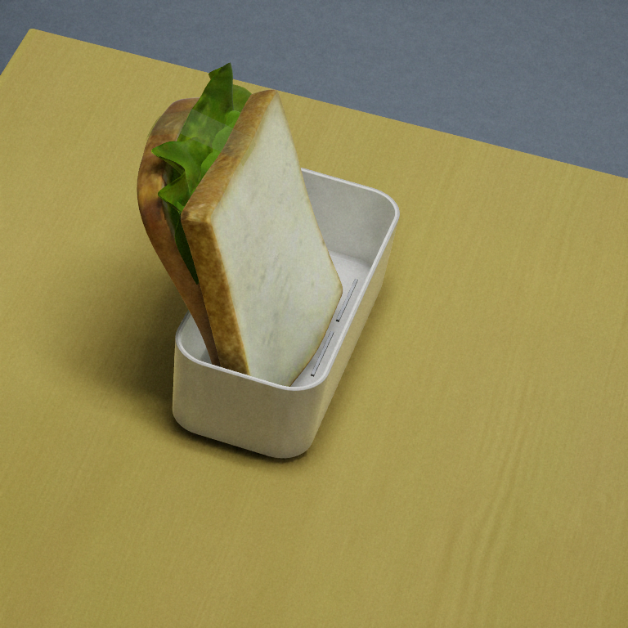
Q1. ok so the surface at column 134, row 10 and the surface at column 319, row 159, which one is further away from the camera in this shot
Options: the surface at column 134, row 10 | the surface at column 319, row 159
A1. the surface at column 134, row 10

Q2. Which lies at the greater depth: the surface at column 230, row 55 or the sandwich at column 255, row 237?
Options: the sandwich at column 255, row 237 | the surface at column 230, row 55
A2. the surface at column 230, row 55

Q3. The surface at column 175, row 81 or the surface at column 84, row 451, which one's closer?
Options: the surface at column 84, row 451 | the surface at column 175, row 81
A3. the surface at column 84, row 451

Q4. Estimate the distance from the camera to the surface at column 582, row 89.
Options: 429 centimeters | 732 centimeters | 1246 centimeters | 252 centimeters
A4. 252 centimeters

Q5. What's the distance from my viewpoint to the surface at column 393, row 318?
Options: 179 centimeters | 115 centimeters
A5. 115 centimeters

